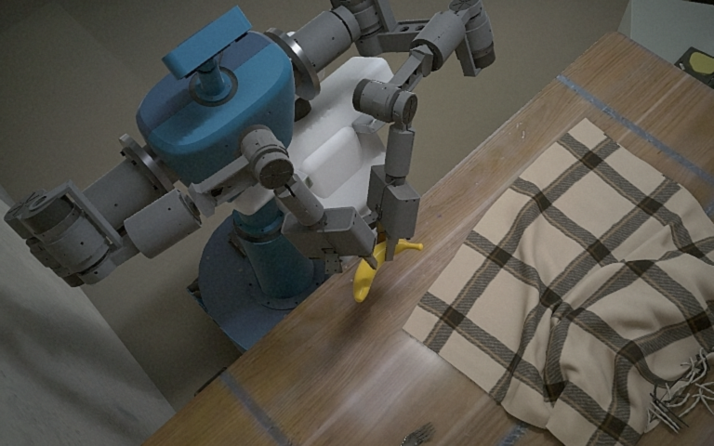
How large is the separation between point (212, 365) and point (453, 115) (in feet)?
4.40

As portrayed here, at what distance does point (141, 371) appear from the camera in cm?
214.1

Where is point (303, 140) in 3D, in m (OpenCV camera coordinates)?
(-0.127, -0.195, 1.524)

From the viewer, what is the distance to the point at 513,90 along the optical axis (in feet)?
8.67

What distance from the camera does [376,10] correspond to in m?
1.36

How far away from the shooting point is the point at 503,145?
4.881 ft

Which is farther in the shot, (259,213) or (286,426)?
(259,213)

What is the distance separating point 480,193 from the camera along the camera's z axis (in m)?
1.43

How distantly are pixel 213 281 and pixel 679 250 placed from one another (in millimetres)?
1323

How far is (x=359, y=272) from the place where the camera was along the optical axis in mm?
1213

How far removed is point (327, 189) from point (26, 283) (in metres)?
0.78

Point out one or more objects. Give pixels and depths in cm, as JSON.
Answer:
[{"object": "red-handled fork", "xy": [414, 439], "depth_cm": 119.5}]

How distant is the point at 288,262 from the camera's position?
1792 millimetres

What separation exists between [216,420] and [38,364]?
0.34 meters

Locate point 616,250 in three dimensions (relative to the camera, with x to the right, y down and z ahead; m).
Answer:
(0.540, 0.057, 1.336)

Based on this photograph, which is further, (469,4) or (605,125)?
(605,125)

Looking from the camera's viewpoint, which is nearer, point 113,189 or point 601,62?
point 113,189

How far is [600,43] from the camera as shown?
1611 millimetres
